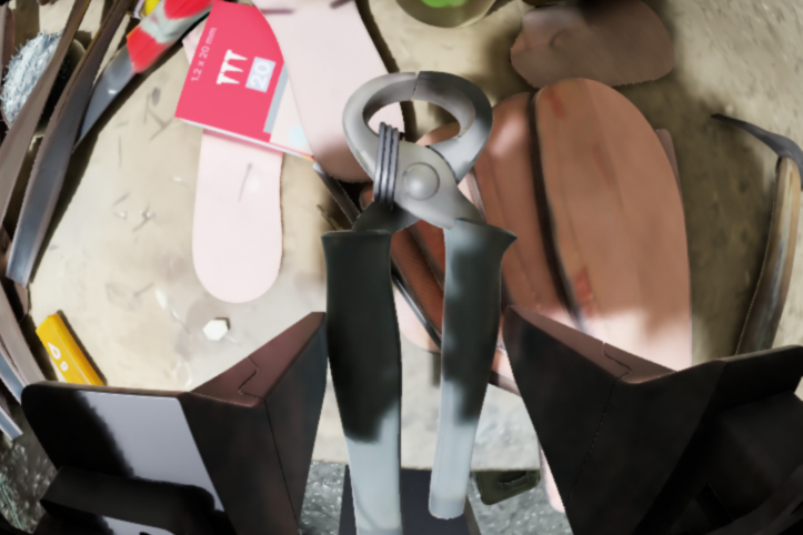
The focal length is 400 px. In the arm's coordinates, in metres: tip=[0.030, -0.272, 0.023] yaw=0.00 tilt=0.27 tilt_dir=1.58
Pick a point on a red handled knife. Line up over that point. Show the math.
Red handled knife: pixel (186, 10)
Where the gripper would land: (393, 285)
Error right in the image ~ -0.103 m
Error up in the image ~ 0.149 m
Image right, in the arm's axes = (cos(yaw), sin(yaw)) = (cos(0.00), sin(0.00)) = (1.000, 0.000)
Image up, in the arm's axes = (-sin(yaw), cos(yaw)) = (0.000, 1.000)
Move = error right * image right + error up * image up = -0.103 * (1.000, 0.000) + 0.149 * (0.000, 1.000) = (-0.103, 0.149) m
Goal = tip + move = (0.030, -0.272) + (-0.103, 0.149) = (-0.073, -0.123) m
Distance to move = sqrt((-0.103)**2 + 0.149**2) = 0.181 m
Lined up before the move (within 0.02 m)? 0.181 >= 0.02, so no
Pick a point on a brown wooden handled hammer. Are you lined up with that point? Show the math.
Brown wooden handled hammer: pixel (763, 329)
Where the gripper would land: (393, 285)
Error right in the image ~ 0.262 m
Error up in the image ~ -0.032 m
Image right, in the arm's axes = (cos(yaw), sin(yaw)) = (cos(0.00), sin(0.00)) = (1.000, 0.000)
Image up, in the arm's axes = (-sin(yaw), cos(yaw)) = (0.000, 1.000)
Move = error right * image right + error up * image up = 0.262 * (1.000, 0.000) + (-0.032) * (0.000, 1.000) = (0.262, -0.032) m
Goal = tip + move = (0.030, -0.272) + (0.262, -0.032) = (0.292, -0.304) m
Distance to move = sqrt(0.262**2 + (-0.032)**2) = 0.264 m
Lined up (within 0.02 m)? 0.264 >= 0.02, so no
